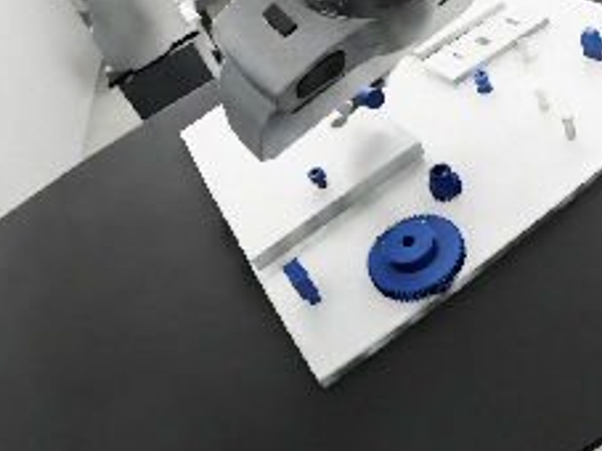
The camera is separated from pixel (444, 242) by 0.339 metres.
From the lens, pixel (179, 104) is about 0.698 metres away.
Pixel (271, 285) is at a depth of 0.398 metres.
